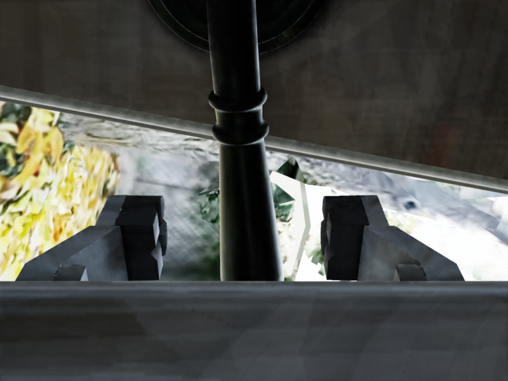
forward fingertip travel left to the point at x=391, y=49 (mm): 68
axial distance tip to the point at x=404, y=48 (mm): 68
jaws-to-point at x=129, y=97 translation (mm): left: 45, then up: 8, then forward: 71
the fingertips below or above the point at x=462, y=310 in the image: above
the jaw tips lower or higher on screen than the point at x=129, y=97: lower
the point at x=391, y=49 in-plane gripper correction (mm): right: 54, then up: 27
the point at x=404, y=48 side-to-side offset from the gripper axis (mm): right: 58
